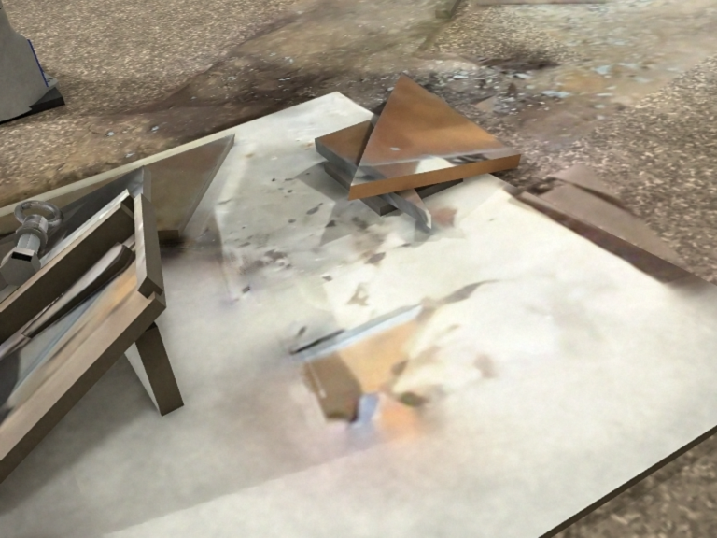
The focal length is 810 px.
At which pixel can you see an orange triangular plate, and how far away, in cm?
[406, 151], 88.6 cm

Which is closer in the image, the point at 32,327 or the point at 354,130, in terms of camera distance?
the point at 32,327

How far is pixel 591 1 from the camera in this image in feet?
4.359

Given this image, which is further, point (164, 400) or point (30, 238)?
point (30, 238)

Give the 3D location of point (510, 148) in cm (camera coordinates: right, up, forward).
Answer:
(17.6, 14.0, 93.8)

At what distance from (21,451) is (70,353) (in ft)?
0.254

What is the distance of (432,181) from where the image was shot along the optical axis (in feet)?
2.845

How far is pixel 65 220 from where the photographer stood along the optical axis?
2.648 feet

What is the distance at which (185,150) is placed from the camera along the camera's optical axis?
1.009 m

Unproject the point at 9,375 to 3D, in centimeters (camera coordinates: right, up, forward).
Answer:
(-27.7, -8.4, 64.2)

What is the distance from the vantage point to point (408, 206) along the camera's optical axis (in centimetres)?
84.0

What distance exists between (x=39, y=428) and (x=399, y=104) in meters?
0.598

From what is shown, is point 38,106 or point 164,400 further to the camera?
point 38,106

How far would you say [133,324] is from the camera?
0.584 metres

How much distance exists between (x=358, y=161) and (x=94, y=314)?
0.385 m

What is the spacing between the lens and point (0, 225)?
2.985ft

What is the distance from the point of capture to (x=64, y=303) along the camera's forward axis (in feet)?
2.160

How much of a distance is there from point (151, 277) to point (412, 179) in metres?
0.343
